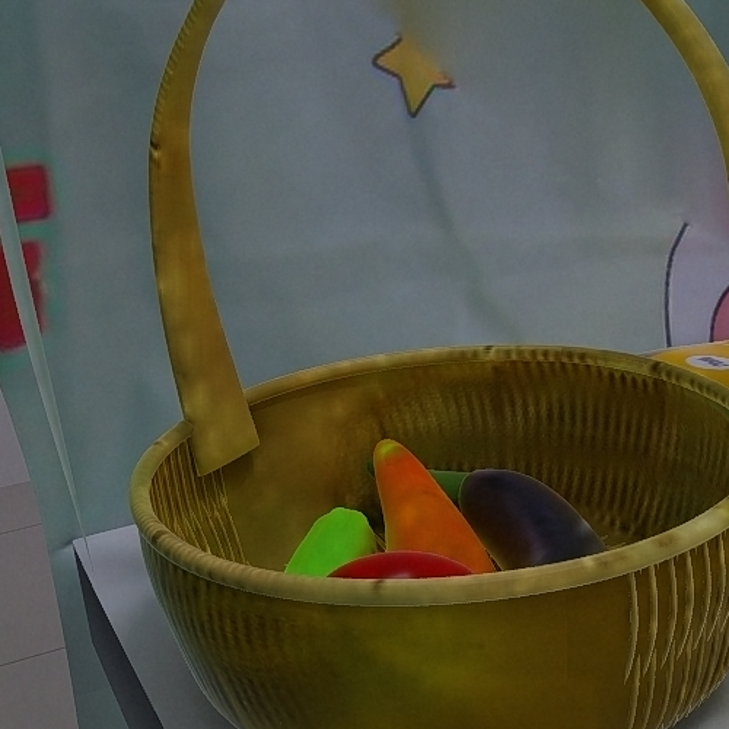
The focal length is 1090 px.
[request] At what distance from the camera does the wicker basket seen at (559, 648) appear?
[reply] Its depth is about 32.2 centimeters.
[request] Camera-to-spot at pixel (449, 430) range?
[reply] Around 55.3 centimeters.
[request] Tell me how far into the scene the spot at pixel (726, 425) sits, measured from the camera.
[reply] 45.2 centimeters.
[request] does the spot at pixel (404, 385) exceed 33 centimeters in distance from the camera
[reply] yes
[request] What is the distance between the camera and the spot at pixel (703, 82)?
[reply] It's 32.7 centimeters away.
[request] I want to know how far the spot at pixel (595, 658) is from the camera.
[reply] 32.8 centimeters, roughly.
